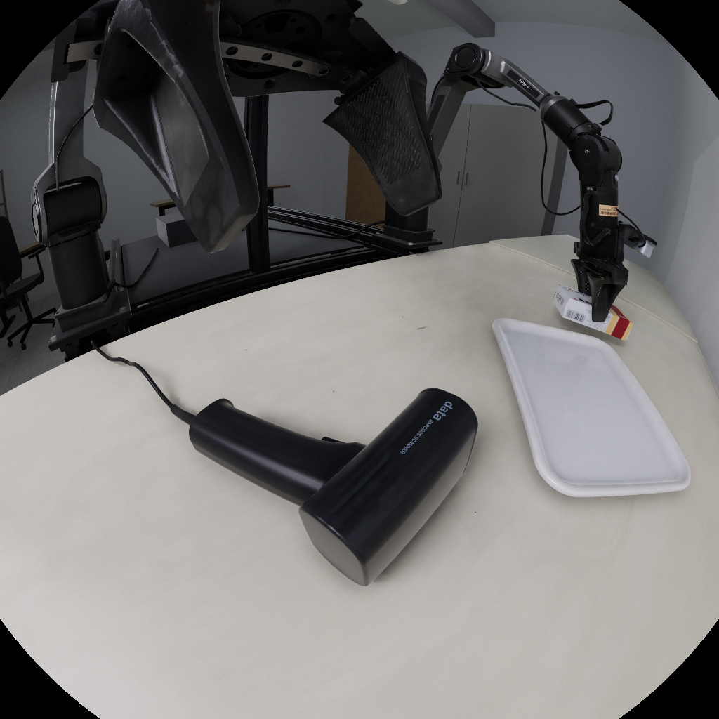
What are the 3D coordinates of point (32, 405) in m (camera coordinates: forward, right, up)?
(0.188, -0.348, -0.049)

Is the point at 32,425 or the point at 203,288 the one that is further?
the point at 203,288

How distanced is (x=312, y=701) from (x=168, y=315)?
1.633ft

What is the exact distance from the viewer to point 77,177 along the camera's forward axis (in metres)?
0.200

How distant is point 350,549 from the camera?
95 millimetres

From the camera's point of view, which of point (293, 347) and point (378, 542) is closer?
point (378, 542)

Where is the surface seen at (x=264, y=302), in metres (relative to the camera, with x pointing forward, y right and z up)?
(0.387, -0.126, 0.076)

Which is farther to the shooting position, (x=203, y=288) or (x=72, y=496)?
(x=203, y=288)

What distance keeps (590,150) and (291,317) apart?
1.425 feet

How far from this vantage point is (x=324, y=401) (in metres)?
0.242

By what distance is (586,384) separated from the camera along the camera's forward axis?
271 mm

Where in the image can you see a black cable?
(186, 418)

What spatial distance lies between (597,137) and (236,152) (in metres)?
0.428

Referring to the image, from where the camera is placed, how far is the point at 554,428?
21.9cm

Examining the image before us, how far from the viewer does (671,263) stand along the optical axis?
0.907 m

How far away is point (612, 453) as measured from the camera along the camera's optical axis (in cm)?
19.2

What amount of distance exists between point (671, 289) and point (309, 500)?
1.613m

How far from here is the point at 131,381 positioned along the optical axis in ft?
0.786

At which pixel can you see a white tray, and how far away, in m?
[553, 387], 0.265 m
